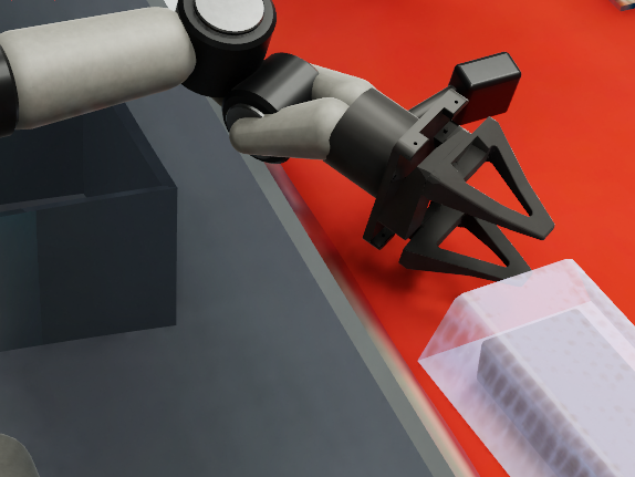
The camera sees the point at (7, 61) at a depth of 1.21 m.
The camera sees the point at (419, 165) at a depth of 1.21 m.
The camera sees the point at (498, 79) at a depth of 1.29 m.
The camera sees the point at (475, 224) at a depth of 1.29 m.
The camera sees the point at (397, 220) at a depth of 1.25 m.
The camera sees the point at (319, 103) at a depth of 1.26 m.
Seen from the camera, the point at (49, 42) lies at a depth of 1.23 m.
